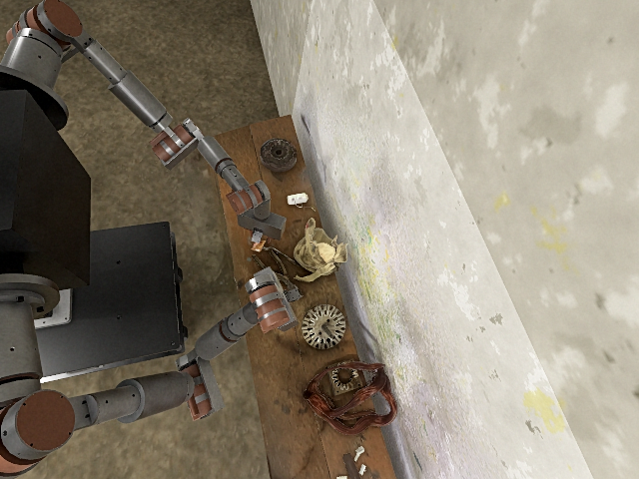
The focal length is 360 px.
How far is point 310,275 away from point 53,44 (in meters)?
0.883

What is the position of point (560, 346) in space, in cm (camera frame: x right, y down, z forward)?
(35.1, 15.6, 52.3)

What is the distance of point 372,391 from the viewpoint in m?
1.057

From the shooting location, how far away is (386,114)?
0.915 m

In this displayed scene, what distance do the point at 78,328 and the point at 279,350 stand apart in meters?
0.638

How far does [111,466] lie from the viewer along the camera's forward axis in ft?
4.267

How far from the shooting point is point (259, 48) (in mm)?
2340

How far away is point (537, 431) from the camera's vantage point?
1.919ft

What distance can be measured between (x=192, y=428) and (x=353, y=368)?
0.751 m

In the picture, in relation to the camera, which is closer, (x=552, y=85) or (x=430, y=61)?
(x=552, y=85)

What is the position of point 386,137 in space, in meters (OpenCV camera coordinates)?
(0.174, -0.265, 0.930)

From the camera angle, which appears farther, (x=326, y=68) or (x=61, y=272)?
(x=326, y=68)

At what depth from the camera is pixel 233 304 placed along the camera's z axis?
1.612 meters

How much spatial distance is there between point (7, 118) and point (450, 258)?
0.852 metres

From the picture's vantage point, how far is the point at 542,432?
0.575 meters

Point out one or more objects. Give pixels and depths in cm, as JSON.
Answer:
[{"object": "large slotted grey disc", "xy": [328, 333], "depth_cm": 102.9}, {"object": "reddish copper wire coil", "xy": [320, 401], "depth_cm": 102.9}, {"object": "small metal stator", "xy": [351, 386], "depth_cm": 106.9}]

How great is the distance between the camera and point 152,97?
3.128ft

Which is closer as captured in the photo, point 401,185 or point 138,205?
point 401,185
